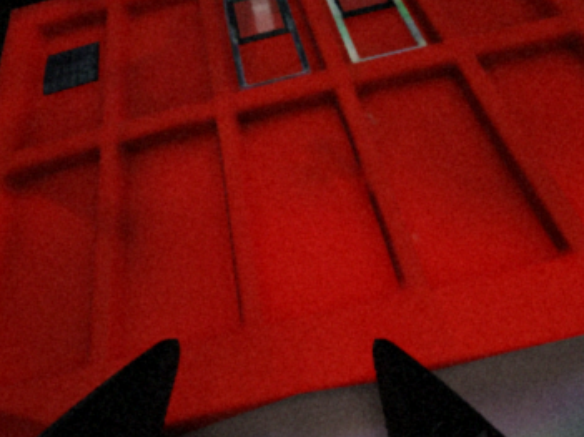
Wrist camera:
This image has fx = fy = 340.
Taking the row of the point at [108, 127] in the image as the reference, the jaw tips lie below it.
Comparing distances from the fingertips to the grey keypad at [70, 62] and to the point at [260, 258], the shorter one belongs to the point at [260, 258].
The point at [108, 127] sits 24.9 centimeters from the camera.
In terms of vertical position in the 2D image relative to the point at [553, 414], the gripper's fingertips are further up.
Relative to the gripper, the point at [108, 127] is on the left.
